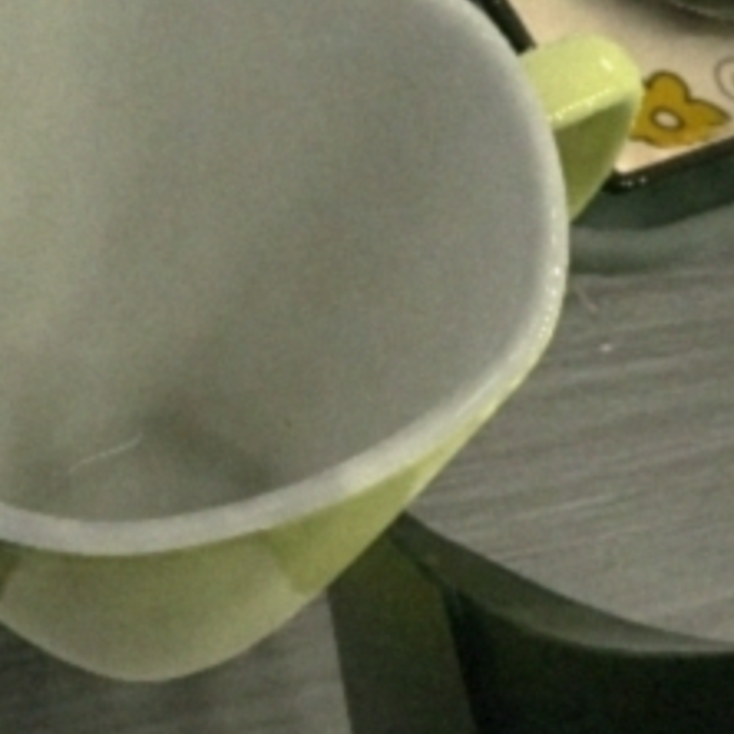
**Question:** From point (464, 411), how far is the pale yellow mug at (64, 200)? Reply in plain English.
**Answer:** Measured in 3D, the distance from point (464, 411) to the pale yellow mug at (64, 200) is 3 inches.

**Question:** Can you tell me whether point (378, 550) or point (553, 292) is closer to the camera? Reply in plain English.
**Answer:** Between point (378, 550) and point (553, 292), the one that comes first in depth is point (553, 292).

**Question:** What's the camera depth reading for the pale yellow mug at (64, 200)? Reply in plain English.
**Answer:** The pale yellow mug at (64, 200) sits 4 inches from the camera.

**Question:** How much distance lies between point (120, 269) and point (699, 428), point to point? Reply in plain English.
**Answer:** The vector from point (120, 269) to point (699, 428) has a length of 8 inches.

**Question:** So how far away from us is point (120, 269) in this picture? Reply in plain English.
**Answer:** In camera coordinates, point (120, 269) has a depth of 5 inches.

